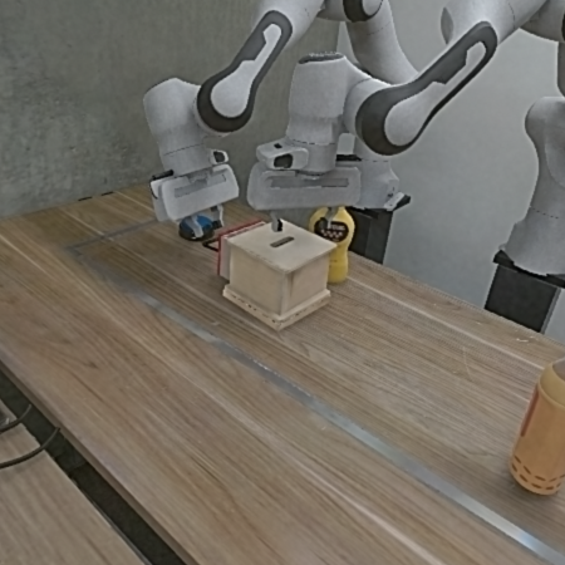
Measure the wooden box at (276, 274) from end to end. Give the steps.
True size ~ 18.8 cm
Endpoints: (229, 269), (326, 281)
Size in the image = sqrt((326 - 229)**2 + (281 - 269)**2) = 98 px
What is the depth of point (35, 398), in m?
0.70
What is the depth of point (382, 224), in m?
1.49
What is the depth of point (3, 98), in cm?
110.1
